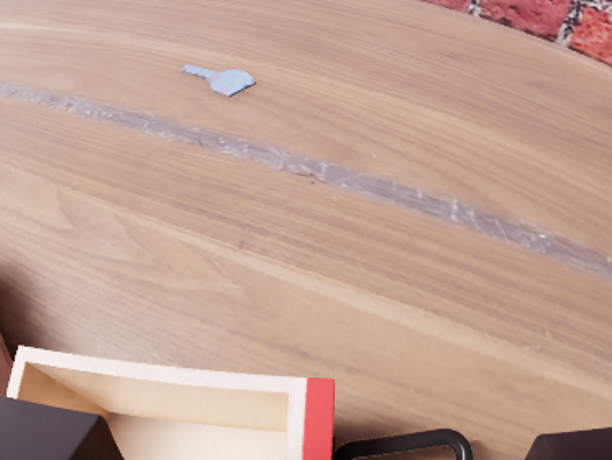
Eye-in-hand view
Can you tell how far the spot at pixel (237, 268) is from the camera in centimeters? The camera is 27 cm from the spot at pixel (237, 268).
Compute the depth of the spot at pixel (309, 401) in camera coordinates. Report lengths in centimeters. Looks like 15 cm.
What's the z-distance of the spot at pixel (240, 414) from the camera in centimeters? It's roughly 19 cm from the lens.
